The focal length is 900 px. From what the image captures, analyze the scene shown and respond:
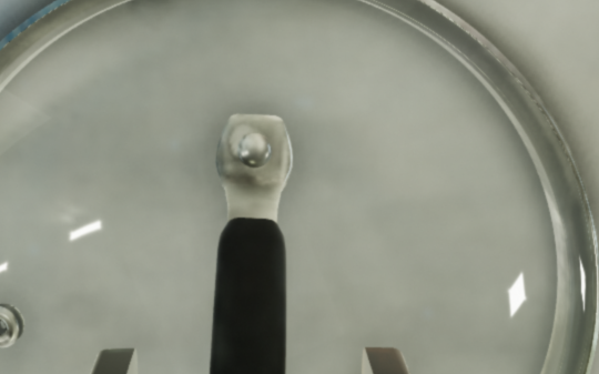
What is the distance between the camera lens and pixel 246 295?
0.159 meters

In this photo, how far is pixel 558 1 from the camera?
21.4 centimetres

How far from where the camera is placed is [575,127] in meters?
0.221

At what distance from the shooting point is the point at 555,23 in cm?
21.5

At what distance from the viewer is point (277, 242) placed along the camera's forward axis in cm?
16.8

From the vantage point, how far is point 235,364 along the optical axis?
0.153 m

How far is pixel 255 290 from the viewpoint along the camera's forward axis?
0.523ft
